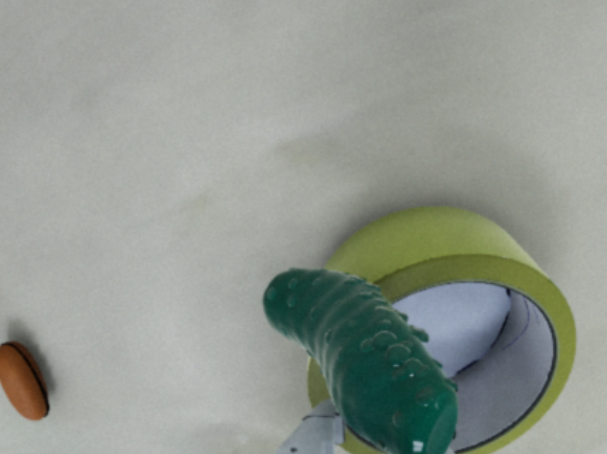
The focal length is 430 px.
Camera frame vertical offset sign from the tool axis for the brown oval toy at (30, 391): down
delta to the surface at (227, 19) (gripper frame): left by 3.8 cm / up by 10.5 cm / forward by 6.8 cm
lateral gap from the gripper to the brown oval toy at (30, 391): left by 15.9 cm
the surface at (51, 367) sideways correction: left by 15.4 cm
TCP to the brown oval toy at (30, 391) along tool axis: 4.3 cm
